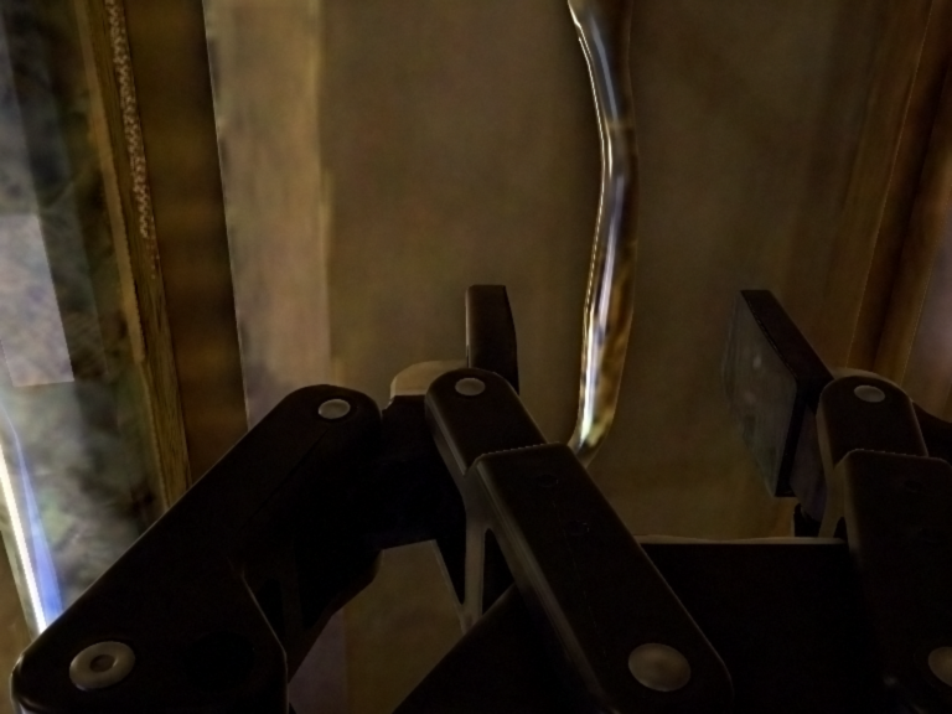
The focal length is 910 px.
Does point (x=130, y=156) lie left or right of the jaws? left
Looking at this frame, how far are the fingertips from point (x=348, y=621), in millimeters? about 103 millimeters
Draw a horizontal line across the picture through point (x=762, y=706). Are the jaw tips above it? yes
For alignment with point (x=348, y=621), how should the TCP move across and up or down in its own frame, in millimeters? left 57 millimeters, down 84 millimeters
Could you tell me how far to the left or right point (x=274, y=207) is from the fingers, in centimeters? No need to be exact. left 6 centimeters
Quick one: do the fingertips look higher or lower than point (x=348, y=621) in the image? higher
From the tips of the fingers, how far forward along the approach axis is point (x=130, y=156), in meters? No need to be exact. about 0.03 meters
